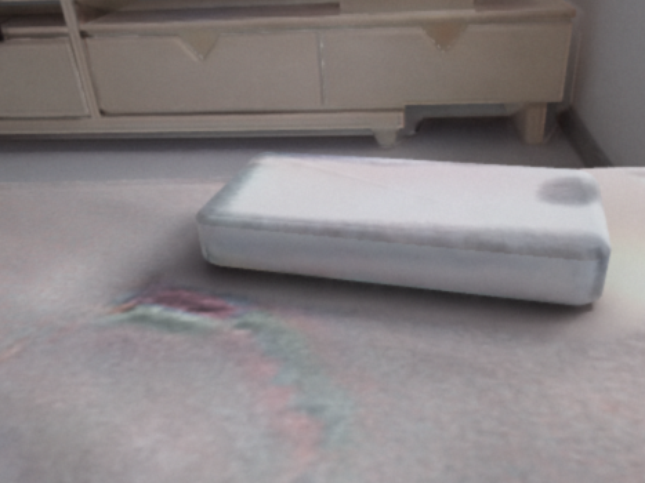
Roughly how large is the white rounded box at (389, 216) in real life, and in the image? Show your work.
Real size ≈ 14.3 cm
Edges: (212, 197), (610, 241)
Size in pixels = √((610 - 212)² + (241 - 197)²) = 400 px
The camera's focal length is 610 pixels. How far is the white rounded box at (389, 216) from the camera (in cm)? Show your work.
Depth = focal length × real size / size in pixels = 610 × 14.3 / 400 = 21.8 cm
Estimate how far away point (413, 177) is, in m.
0.24
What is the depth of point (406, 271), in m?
0.21
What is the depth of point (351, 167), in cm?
25.4
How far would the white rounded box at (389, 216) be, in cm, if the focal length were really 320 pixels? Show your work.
Depth = focal length × real size / size in pixels = 320 × 14.3 / 400 = 11.4 cm
